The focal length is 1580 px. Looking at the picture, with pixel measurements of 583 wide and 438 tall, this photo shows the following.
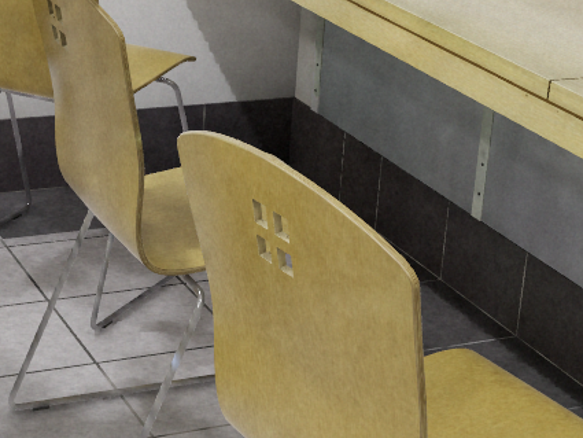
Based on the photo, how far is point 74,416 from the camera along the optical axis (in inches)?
108.88

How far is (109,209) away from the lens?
233.1cm

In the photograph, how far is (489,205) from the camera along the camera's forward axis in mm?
3252

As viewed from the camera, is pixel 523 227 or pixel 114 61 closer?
pixel 114 61

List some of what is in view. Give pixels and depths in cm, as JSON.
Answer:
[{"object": "wooden chair", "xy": [87, 56], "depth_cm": 221.9}]

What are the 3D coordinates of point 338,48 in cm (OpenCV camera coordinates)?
(11.2, -40.8, 378.4)

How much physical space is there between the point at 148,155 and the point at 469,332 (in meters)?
1.07

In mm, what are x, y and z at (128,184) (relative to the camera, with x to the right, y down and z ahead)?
(-233, -49, 2249)

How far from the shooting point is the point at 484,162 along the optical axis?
324.4cm

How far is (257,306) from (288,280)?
0.10 meters

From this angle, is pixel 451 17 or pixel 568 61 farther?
pixel 451 17

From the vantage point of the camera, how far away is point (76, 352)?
3003 millimetres

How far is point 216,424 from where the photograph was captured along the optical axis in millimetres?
2774

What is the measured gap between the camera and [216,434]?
2.74 m

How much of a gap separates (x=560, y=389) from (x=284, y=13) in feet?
4.47

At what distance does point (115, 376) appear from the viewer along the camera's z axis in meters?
2.92

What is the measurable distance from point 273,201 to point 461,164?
1.83 m

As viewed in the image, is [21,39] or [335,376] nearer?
[335,376]
